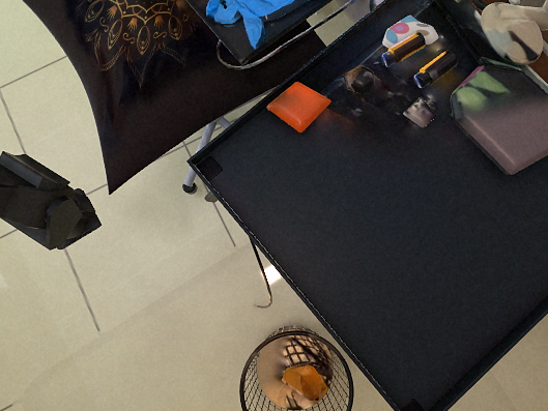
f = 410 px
The short black cylinder @ <445, 61> and the flat rectangular block @ <529, 136> sit about 121 millimeters from each other.
From where the picture was taken, the orange sponge block @ <297, 108> is about 451 millimeters away.
Of the short black cylinder @ <445, 61> and the orange wrapper @ <310, 380>, the shallower in depth is the short black cylinder.
Measured in 3D, the distance from the orange sponge block @ <297, 108> to the point at <336, 71> is 77 millimeters.
In camera coordinates, the flat rectangular block @ <529, 136> has a depth of 433 millimeters.
The distance between the camera and the point at <367, 104> comes out to 475 millimeters.
Measured from the camera, the point at <336, 71> is 482 millimeters away.
